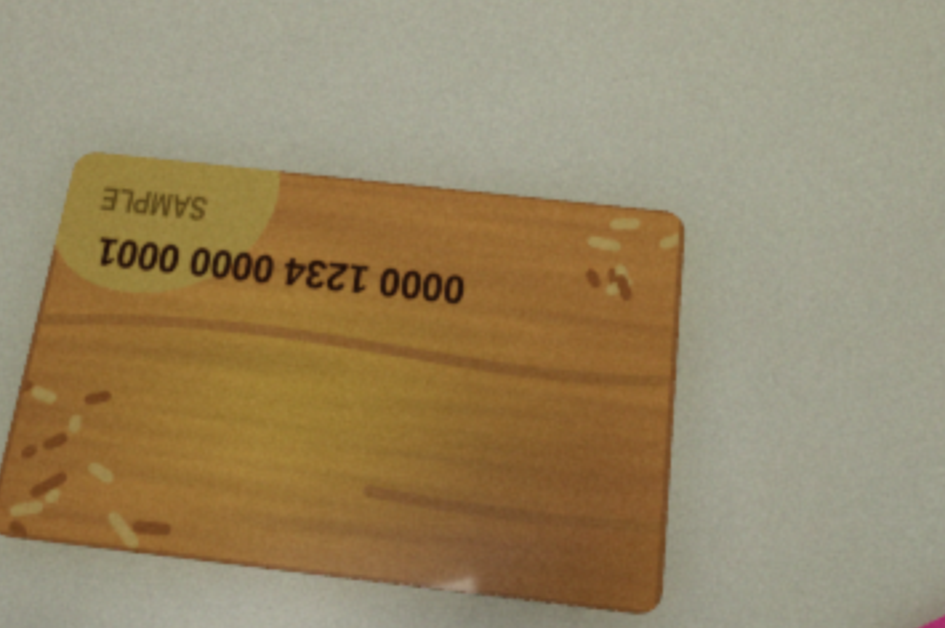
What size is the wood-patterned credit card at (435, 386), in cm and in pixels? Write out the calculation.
Physical size ≈ 8.7 cm
Edges: (32, 339), (672, 415)
Size in pixels = √((672 − 32)² + (415 − 339)²) = 644 px
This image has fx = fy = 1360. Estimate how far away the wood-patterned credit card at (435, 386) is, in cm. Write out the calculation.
Distance from the camera = focal length × physical size / size in pixels = 1360 × 8.7 / 644 = 18.4 cm
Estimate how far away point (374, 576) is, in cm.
17.3
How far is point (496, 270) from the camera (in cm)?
18.7
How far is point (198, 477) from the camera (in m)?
0.18
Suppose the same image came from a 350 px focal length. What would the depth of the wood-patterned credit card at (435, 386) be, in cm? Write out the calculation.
Distance from the camera = focal length × physical size / size in pixels = 350 × 8.7 / 644 = 4.7 cm
